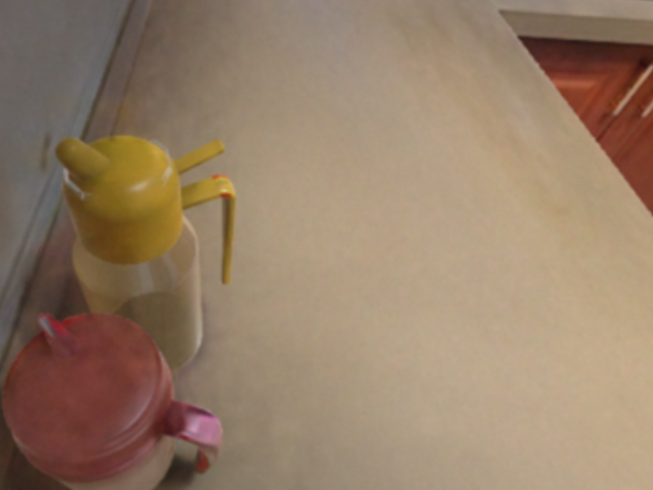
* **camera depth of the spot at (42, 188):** 327 millimetres.
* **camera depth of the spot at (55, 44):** 350 millimetres.
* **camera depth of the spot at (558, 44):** 989 millimetres.
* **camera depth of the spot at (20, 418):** 184 millimetres.
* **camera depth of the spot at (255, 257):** 421 millimetres.
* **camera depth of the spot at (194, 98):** 572 millimetres.
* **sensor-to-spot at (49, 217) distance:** 342 millimetres.
